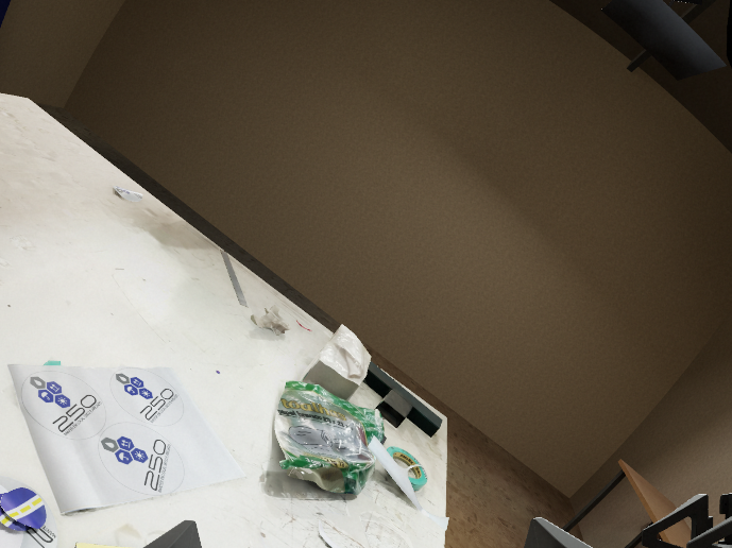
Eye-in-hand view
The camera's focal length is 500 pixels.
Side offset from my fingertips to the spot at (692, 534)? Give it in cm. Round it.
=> 32 right
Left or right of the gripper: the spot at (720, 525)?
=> right
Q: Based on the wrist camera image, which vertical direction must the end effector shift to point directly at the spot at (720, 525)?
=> down
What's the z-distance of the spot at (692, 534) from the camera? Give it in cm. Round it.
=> 36
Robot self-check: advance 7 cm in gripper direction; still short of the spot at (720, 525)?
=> Yes.
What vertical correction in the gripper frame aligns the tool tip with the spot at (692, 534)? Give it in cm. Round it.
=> 21 down
